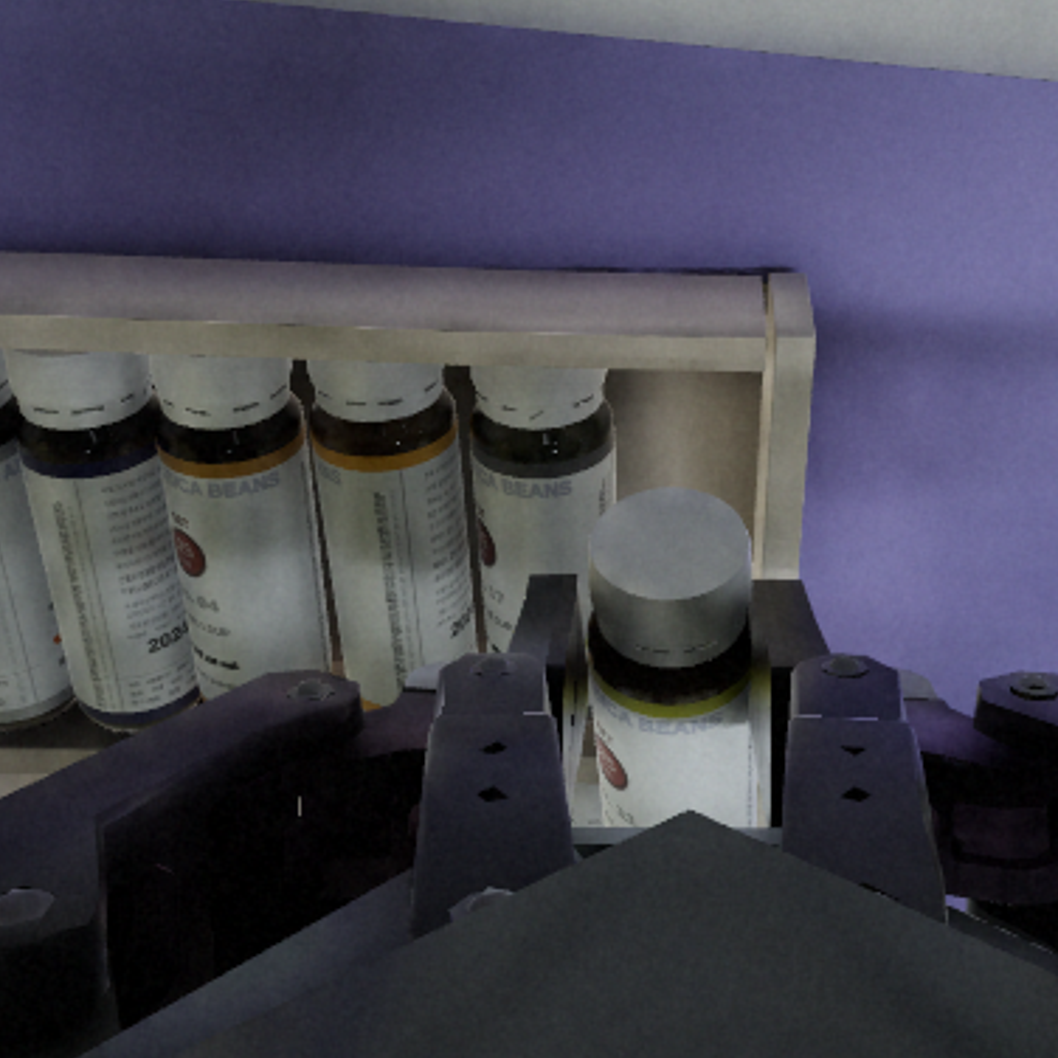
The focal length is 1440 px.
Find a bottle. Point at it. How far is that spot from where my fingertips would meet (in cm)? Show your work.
Where the fingertips would meet: pixel (669, 649), depth ≈ 20.1 cm
Bottle: pixel (240, 606), depth ≈ 24.5 cm
Ahead = object depth - fingertip depth = 24.5 - 20.1 = 4.4 cm
Right of the fingertips ≈ -7.2 cm
Down from the fingertips ≈ 0.0 cm
Total distance = sqrt(ahead^2 + right^2 + down^2) = sqrt(4.4^2 + (-7.2)^2 + 0.0^2) = 8.4 cm
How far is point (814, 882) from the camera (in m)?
0.07
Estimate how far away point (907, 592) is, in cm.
27.5
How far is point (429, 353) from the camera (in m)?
0.22
